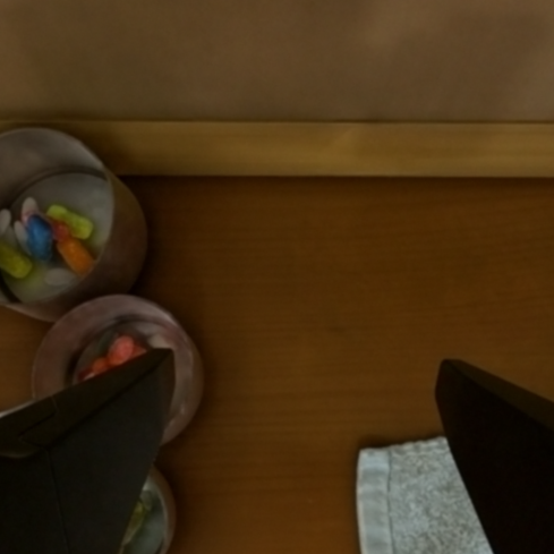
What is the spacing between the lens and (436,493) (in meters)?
0.208

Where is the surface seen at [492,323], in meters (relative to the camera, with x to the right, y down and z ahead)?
(0.114, 0.025, 0.242)

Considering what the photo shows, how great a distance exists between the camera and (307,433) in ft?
0.724

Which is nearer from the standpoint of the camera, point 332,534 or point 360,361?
point 332,534

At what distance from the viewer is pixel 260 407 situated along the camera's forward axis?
0.225 metres

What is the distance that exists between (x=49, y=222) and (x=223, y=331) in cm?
10.1

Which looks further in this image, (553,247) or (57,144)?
(553,247)

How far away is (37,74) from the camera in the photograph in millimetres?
210

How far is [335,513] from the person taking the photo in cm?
20.7

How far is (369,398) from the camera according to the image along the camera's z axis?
0.746ft

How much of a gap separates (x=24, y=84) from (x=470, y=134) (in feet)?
0.686

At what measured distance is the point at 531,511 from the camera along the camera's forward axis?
0.071 meters

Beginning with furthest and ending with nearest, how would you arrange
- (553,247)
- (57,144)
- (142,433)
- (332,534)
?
(553,247), (57,144), (332,534), (142,433)

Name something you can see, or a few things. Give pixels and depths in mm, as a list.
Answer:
- yellow jelly sweet [8, 261]: 239 mm
- orange jelly sweet [79, 260]: 237 mm

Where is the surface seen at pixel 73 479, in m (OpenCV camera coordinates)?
(-0.029, 0.029, 0.063)

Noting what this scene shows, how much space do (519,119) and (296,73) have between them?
112mm

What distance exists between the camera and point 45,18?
0.613ft

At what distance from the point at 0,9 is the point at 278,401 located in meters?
0.195
